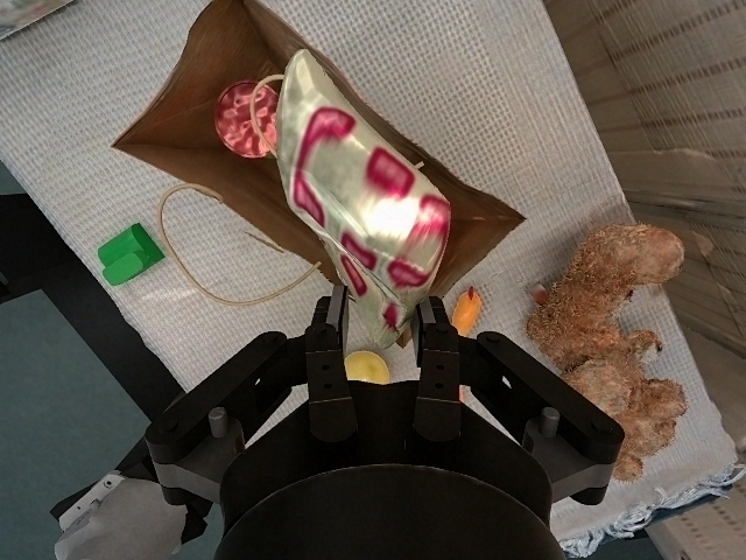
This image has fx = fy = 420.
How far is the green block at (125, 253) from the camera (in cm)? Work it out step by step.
Physical size: about 6.4 cm
Edge pixels: (114, 237), (139, 274)
Apparent size = sqrt((139 - 114)^2 + (274 - 237)^2) = 45 px
Distance from the camera = focal length * physical size / apparent size = 420 * 6.4 / 45 = 59.7 cm
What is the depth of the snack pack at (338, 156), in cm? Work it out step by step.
Physical size: about 10.6 cm
Edge pixels: (285, 71), (426, 296)
Apparent size = sqrt((426 - 285)^2 + (296 - 71)^2) = 266 px
Distance from the camera = focal length * physical size / apparent size = 420 * 10.6 / 266 = 16.7 cm
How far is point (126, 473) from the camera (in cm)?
69.9
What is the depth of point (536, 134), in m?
0.56
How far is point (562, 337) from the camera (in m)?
0.55
